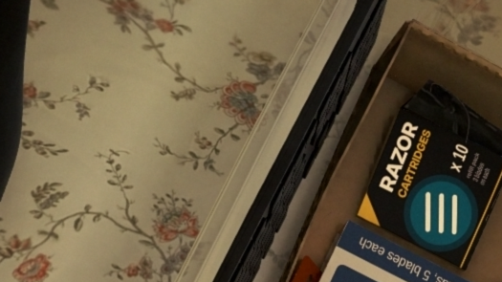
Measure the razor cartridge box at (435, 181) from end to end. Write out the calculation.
True size ~ 11.4 cm
Edges: (406, 242), (471, 108)
Size in the image = sqrt((471 - 406)**2 + (242 - 108)**2) = 149 px
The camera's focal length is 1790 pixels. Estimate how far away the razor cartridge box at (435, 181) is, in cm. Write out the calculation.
Distance = focal length * true size / size in the image = 1790 * 11.4 / 149 = 137.0 cm
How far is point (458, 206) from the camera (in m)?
1.371
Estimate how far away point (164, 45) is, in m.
1.374
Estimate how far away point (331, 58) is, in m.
1.273
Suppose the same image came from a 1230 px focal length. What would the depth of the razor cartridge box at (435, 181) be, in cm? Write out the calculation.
Distance = focal length * true size / size in the image = 1230 * 11.4 / 149 = 94.1 cm
